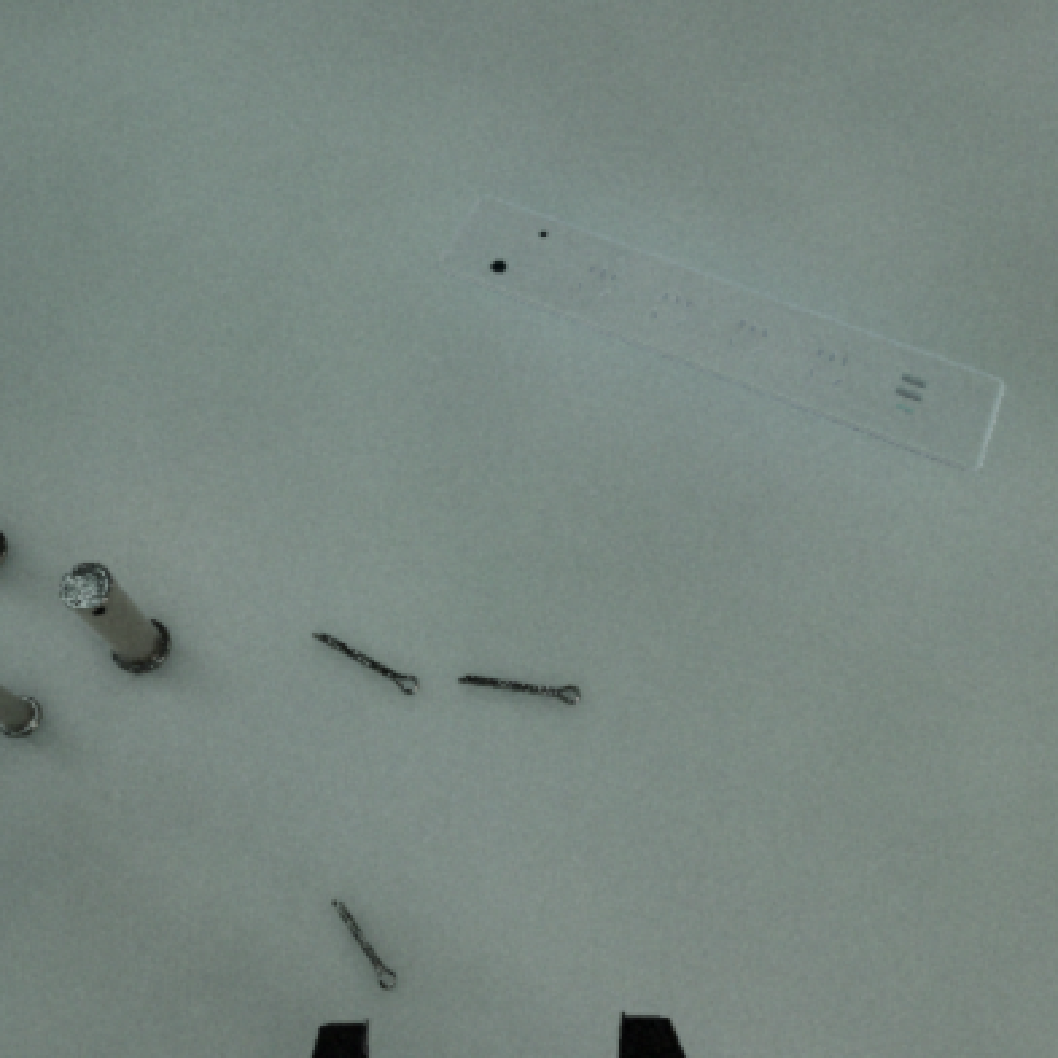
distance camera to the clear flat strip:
44.0 cm
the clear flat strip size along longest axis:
29.1 cm
